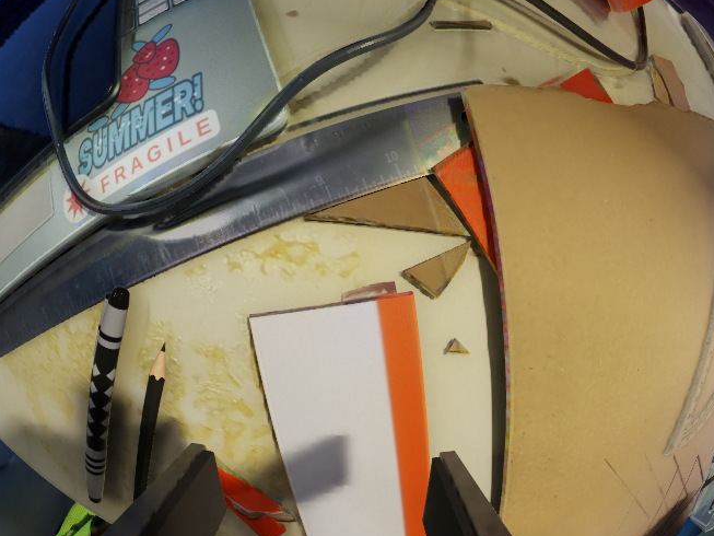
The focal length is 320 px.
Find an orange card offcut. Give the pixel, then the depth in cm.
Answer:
[463, 182], 10.6 cm

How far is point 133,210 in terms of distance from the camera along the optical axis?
9.1 centimetres

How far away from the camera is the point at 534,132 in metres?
0.101

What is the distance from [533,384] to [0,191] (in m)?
0.267

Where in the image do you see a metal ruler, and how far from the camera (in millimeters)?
[119, 248], 105 millimeters

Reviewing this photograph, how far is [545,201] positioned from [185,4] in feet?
0.567

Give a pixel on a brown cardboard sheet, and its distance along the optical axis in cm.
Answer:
(578, 335), 10.6 cm

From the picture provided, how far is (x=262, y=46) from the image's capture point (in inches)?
3.72

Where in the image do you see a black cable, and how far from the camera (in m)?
[244,142], 0.089 m

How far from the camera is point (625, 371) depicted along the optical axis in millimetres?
107

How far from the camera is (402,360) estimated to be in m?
0.109

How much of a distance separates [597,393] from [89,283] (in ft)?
0.761

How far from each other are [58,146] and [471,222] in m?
0.167

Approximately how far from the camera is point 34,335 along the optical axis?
103mm

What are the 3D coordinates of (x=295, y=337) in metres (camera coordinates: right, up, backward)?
(-0.021, -0.024, -0.108)

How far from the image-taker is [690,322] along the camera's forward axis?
0.349ft

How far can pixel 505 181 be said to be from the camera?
102 millimetres

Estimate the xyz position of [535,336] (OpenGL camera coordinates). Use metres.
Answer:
(0.068, -0.026, -0.106)
